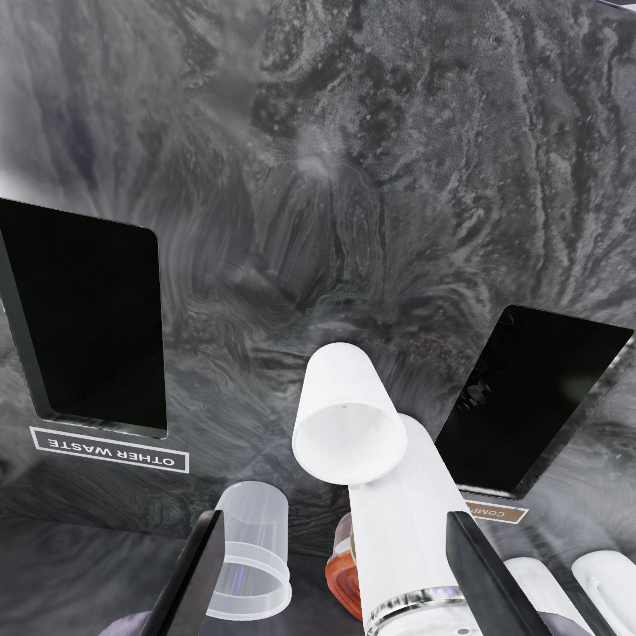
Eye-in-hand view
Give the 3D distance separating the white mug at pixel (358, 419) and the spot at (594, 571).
Close to 445 mm.
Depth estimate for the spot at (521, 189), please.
The spot at (521, 189) sits about 159 mm away.
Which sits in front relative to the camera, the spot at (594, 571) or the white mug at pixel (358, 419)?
The white mug at pixel (358, 419) is nearer.
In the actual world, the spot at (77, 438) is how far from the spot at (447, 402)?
That's roughly 419 mm.
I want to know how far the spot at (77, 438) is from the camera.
250 mm or so.
